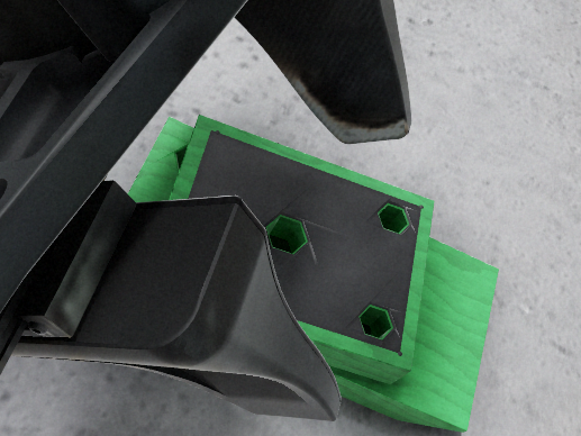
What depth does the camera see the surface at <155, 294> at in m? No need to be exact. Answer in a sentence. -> The depth is 0.10 m.
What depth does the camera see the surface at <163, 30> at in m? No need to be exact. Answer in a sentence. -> The depth is 0.10 m.
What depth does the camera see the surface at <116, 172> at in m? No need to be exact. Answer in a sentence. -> The depth is 0.24 m.
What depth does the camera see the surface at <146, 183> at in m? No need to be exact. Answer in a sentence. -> The depth is 0.22 m.
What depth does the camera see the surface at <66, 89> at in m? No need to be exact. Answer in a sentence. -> The depth is 0.11 m.
